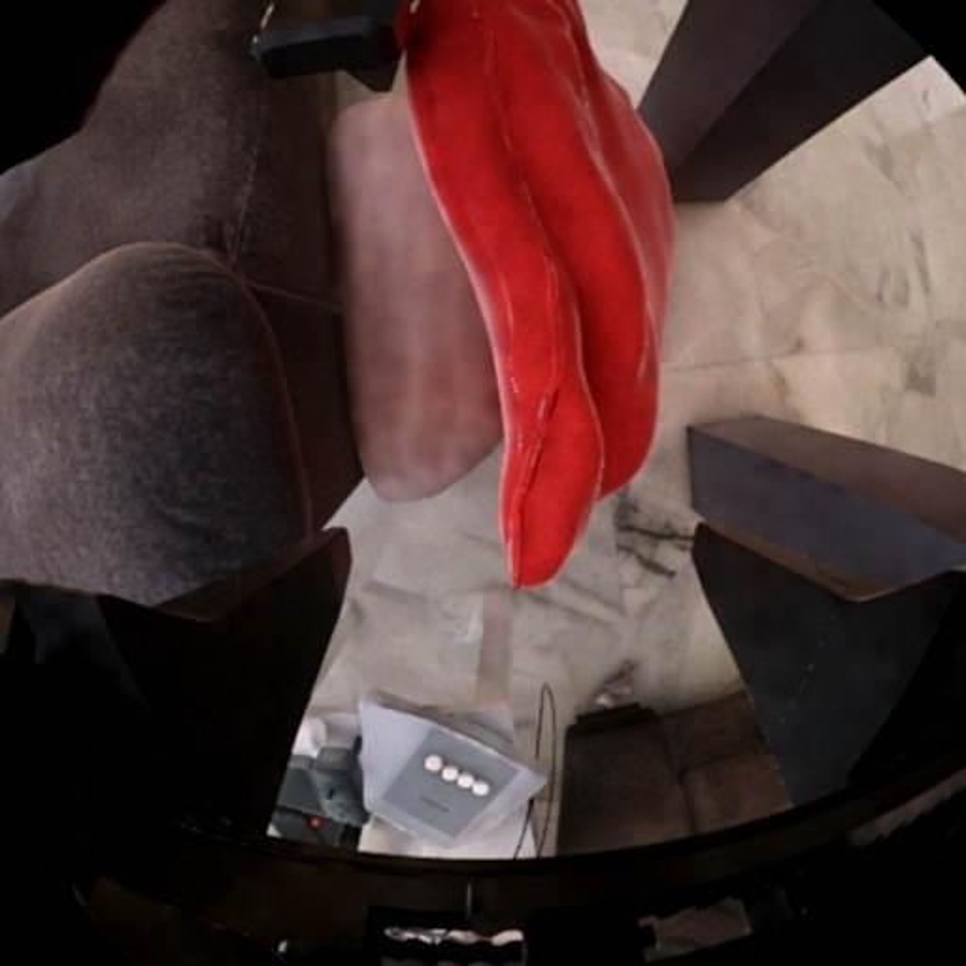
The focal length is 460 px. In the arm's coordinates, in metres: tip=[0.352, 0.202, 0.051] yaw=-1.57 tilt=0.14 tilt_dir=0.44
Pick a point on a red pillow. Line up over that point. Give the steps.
Red pillow: pixel (519, 151)
Where the gripper would land: (523, 493)
Error right in the picture ≈ 0.001 m
Error up in the picture ≈ 0.135 m
Picture right, in the arm's axes = (cos(yaw), sin(yaw)) = (cos(-1.57), sin(-1.57)) = (0.001, -1.000)
Picture up, in the arm's axes = (-sin(yaw), cos(yaw)) = (1.000, 0.001)
Move = error right × picture right + error up × picture up = 0.001 × (0.001, -1.000) + 0.135 × (1.000, 0.001) = (0.135, -0.001) m
Target = tip + move = (0.352, 0.202) + (0.135, -0.001) = (0.487, 0.201) m
Distance to move = √(0.135² + (-0.001)²) = 0.135 m
Already lined up (within 0.02 m)? 0.135 ≥ 0.02, so no
